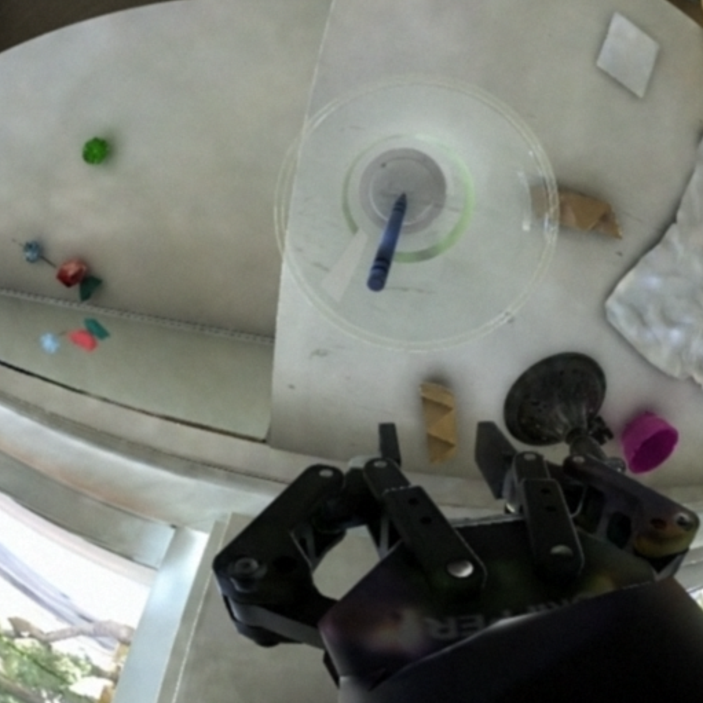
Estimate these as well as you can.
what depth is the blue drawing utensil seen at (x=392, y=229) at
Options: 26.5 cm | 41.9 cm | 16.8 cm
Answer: 16.8 cm
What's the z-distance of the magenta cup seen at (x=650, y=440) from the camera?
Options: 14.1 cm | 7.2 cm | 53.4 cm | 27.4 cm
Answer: 27.4 cm
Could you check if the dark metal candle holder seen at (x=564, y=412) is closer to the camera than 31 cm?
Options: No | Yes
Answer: Yes
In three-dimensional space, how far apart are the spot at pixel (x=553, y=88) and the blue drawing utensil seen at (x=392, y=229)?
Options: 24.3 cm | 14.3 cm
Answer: 14.3 cm
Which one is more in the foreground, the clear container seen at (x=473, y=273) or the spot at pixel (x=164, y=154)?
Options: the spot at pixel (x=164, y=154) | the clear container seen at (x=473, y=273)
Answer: the clear container seen at (x=473, y=273)
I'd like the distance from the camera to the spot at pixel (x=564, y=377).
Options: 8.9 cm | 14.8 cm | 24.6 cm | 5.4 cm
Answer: 24.6 cm
